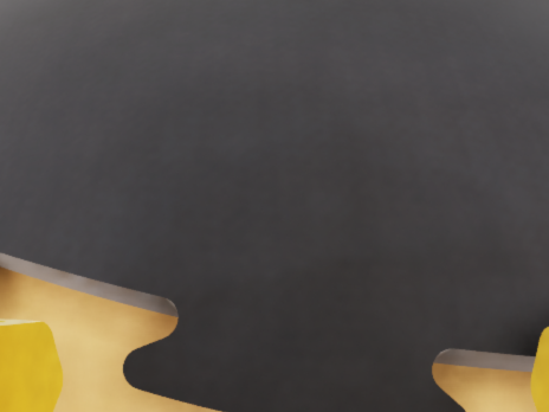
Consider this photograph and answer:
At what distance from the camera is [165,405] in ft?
0.31

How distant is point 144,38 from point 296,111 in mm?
59

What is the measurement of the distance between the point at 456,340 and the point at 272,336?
0.04 m

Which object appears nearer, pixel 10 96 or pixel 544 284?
pixel 544 284

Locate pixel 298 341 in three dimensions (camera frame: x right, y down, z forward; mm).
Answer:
(4, 26, 77)

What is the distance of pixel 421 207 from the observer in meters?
0.09

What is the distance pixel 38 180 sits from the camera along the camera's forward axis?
0.10 metres

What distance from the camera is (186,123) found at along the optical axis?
10.4 cm

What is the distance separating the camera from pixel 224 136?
0.10 metres

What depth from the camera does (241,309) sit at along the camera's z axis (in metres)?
0.08

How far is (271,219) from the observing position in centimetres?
9.0

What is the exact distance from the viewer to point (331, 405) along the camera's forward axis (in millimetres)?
70

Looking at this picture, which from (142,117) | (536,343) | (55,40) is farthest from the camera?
(55,40)

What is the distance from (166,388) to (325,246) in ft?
0.14

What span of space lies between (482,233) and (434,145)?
26 mm

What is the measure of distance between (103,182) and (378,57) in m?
0.08

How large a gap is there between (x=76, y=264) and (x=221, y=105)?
53mm

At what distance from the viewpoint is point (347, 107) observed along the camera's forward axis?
0.346ft

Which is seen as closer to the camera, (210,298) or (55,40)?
(210,298)

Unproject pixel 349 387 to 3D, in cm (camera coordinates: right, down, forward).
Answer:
(1.3, 3.3, 7.2)

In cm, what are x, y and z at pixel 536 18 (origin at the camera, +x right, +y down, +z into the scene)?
(10.0, -7.5, 13.1)

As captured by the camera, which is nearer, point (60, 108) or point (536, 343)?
point (536, 343)

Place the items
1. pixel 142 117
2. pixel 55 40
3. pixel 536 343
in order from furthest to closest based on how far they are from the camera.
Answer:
pixel 55 40
pixel 142 117
pixel 536 343
